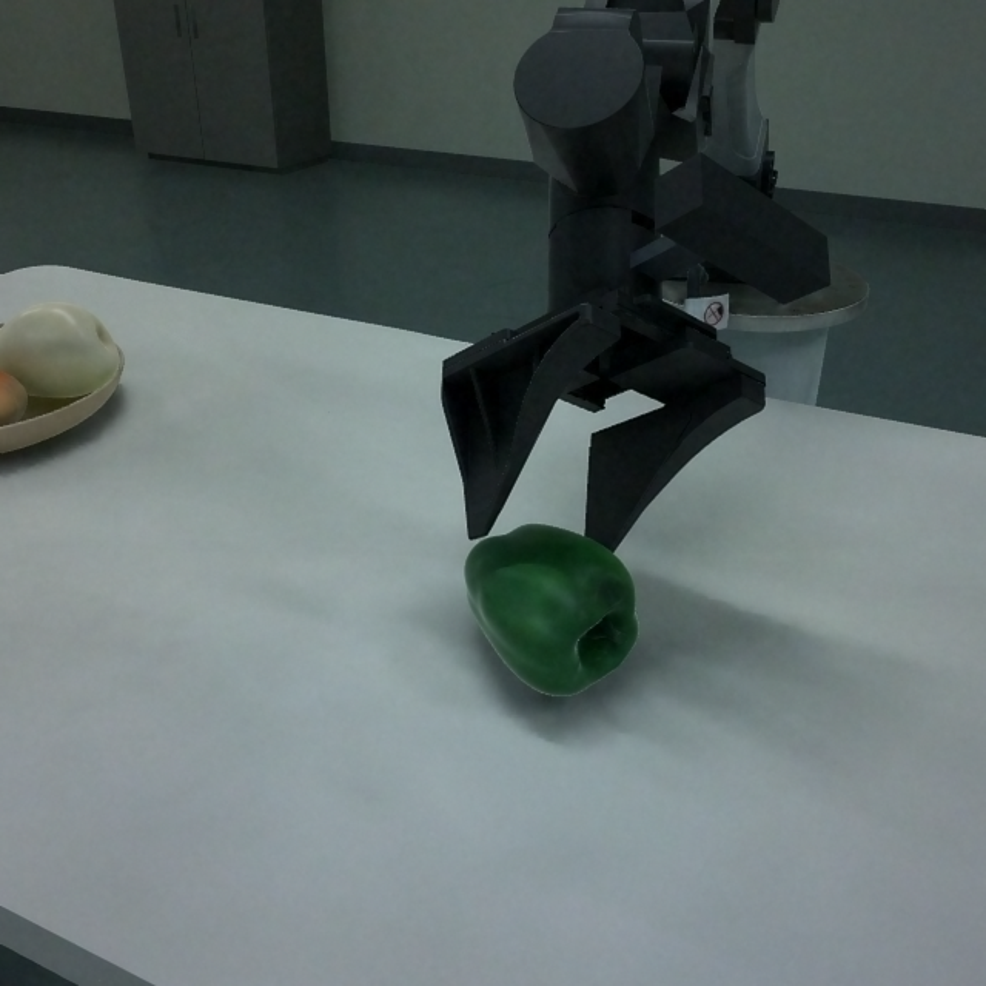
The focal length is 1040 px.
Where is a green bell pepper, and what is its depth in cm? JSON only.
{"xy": [547, 595], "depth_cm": 45.7}
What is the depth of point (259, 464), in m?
0.695
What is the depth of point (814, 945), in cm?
36.9
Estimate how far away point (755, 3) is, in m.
0.725
